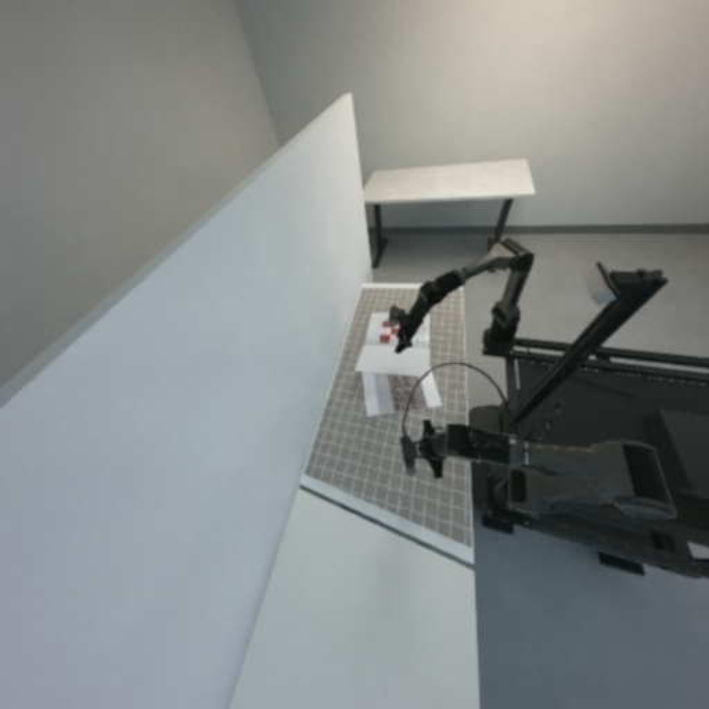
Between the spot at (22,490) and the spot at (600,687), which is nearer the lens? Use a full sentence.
Between the spot at (600,687) and the spot at (22,490), the lens is nearest to the spot at (22,490).
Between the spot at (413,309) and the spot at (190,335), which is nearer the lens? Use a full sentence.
Between the spot at (190,335) and the spot at (413,309), the lens is nearest to the spot at (190,335).
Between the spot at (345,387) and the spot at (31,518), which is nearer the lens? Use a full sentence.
Between the spot at (31,518) and the spot at (345,387), the lens is nearest to the spot at (31,518).
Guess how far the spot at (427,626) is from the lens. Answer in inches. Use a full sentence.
The distance between the lens and the spot at (427,626) is 23.8 inches.
